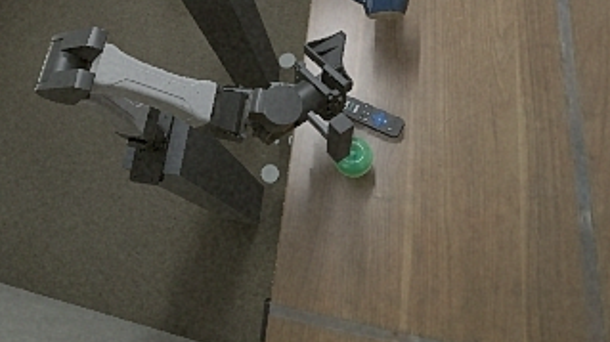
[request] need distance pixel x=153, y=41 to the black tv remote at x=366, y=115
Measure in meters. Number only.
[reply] 1.5
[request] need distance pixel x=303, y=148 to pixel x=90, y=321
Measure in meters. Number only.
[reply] 1.1
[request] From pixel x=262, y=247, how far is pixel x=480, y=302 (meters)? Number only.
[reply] 1.0
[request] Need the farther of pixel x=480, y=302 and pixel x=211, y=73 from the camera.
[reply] pixel x=211, y=73
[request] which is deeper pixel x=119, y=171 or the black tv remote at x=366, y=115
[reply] pixel x=119, y=171
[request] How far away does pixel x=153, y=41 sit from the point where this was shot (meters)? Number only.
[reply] 2.0
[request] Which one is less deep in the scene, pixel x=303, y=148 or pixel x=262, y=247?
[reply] pixel x=303, y=148
